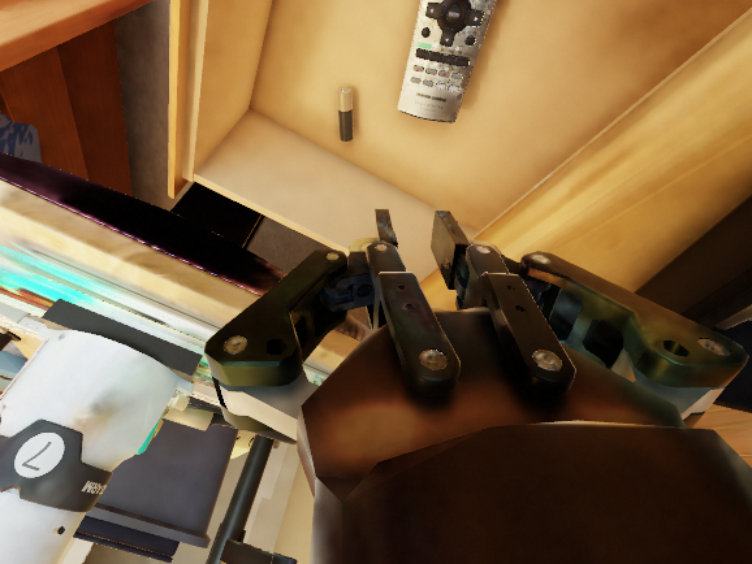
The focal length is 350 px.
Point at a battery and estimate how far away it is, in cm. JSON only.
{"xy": [348, 104], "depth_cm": 32.0}
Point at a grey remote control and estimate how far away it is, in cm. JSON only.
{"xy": [437, 66], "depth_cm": 26.8}
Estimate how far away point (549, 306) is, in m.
0.130
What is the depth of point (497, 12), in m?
0.254
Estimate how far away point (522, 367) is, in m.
0.076
